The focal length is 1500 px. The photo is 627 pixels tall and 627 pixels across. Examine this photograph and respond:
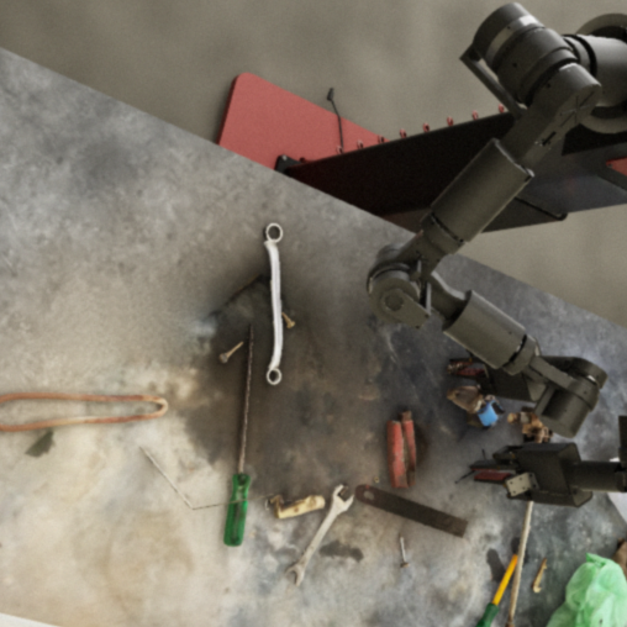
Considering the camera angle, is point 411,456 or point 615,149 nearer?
point 615,149

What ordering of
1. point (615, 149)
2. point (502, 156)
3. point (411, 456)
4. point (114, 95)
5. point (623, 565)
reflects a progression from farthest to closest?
1. point (114, 95)
2. point (623, 565)
3. point (411, 456)
4. point (615, 149)
5. point (502, 156)

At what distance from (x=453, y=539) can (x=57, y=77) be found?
38.74 inches

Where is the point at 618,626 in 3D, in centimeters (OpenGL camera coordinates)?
(50.9, -52.1, -249.6)

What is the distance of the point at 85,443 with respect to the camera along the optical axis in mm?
2106

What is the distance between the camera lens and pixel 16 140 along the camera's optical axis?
2.075m

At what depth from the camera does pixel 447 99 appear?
136.47 inches

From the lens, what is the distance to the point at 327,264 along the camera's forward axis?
2.353 metres

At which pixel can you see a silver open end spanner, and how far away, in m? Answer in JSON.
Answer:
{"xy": [304, 559], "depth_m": 2.291}

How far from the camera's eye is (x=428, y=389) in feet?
8.041

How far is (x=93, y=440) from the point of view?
211.3cm

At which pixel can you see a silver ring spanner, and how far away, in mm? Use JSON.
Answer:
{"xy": [278, 321], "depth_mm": 2277}

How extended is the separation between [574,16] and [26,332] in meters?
2.087

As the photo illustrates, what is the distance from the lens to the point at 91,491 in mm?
2108

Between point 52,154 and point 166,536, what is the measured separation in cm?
57.0

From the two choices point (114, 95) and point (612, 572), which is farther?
point (114, 95)

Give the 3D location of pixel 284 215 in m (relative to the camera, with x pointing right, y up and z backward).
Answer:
(-0.045, 0.152, -2.314)

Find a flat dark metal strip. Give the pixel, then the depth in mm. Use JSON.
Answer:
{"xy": [446, 523], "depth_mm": 2452}

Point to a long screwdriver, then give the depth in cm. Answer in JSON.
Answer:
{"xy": [237, 519], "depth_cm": 220.5}

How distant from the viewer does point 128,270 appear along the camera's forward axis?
2.160 metres

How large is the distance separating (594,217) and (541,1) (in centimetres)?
54.4
